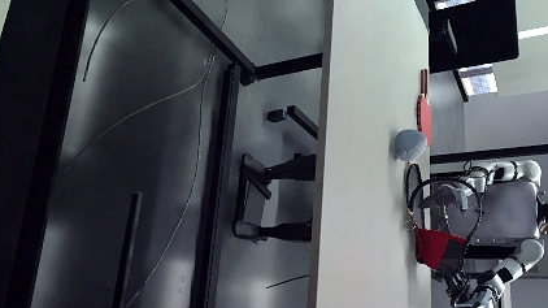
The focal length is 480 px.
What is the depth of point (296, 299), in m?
2.299
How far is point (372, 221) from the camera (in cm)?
100.7
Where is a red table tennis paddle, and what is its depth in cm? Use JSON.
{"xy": [423, 122], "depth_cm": 146.4}
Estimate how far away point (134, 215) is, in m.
0.953
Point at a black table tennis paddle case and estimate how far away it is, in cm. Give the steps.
Position in the image: (449, 228)
Endpoints: (406, 210), (473, 233)
Size in the image = √((473 − 406)² + (233 − 210)²) = 71 px
Actual size ≈ 17.5 cm
Distance from the camera = focal length × actual size ÷ size in the image = 480 × 17.5 ÷ 71 = 118.3 cm
